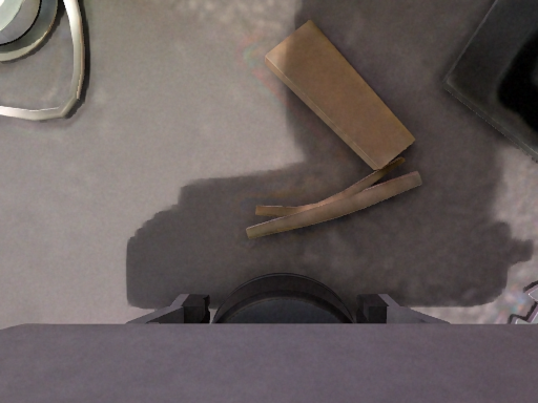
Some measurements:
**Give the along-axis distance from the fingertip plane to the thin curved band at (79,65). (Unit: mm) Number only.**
7

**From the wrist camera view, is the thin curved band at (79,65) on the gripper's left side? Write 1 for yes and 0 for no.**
1

